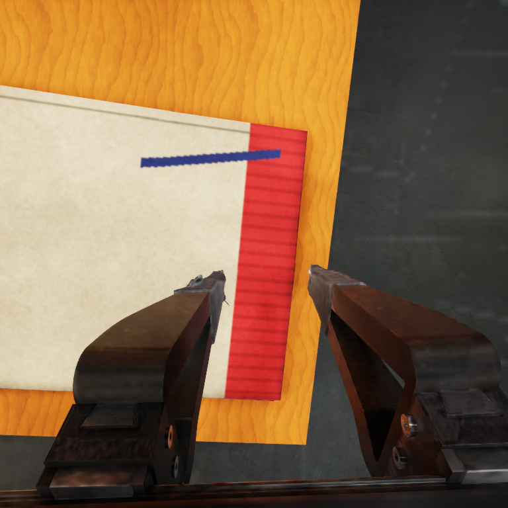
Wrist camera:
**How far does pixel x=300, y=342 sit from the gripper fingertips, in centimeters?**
7.1cm

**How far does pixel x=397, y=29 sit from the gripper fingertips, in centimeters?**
27.7cm

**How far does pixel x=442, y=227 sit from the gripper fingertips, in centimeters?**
23.3cm

